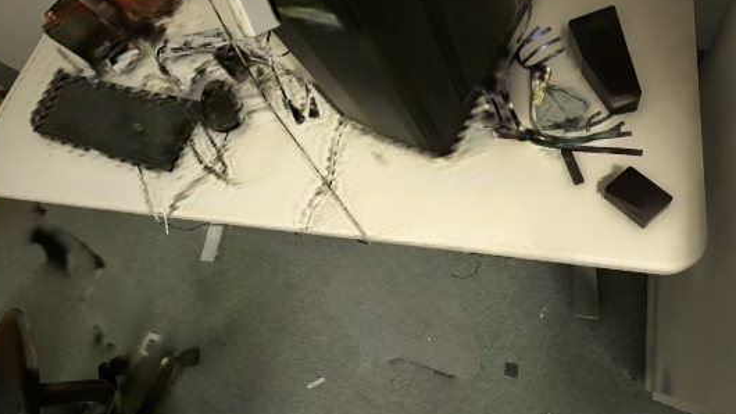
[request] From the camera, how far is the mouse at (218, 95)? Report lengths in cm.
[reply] 82.3 cm
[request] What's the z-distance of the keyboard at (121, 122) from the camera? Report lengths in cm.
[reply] 93.7 cm
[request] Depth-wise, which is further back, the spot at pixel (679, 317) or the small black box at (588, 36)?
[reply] The spot at pixel (679, 317)
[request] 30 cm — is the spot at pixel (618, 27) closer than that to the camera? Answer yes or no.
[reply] No
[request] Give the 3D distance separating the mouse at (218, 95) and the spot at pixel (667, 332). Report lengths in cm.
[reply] 99.9 cm
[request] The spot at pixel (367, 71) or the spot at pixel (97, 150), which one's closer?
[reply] The spot at pixel (367, 71)
